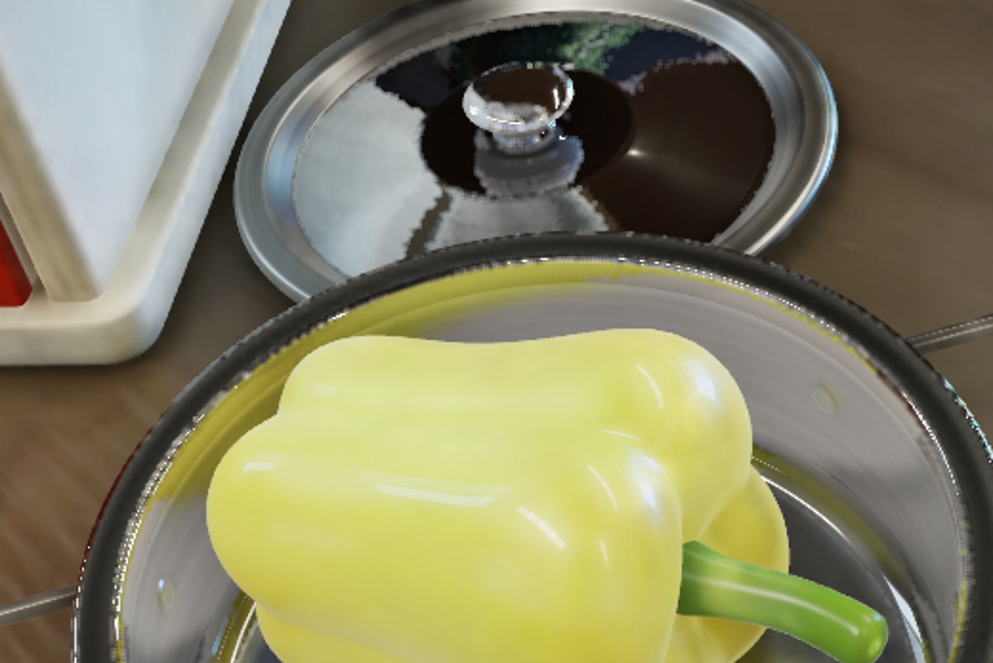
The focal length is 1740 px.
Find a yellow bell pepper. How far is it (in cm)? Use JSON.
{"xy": [545, 474], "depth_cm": 17.0}
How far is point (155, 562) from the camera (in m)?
0.204
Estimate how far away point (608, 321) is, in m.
0.224
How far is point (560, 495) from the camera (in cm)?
16.8
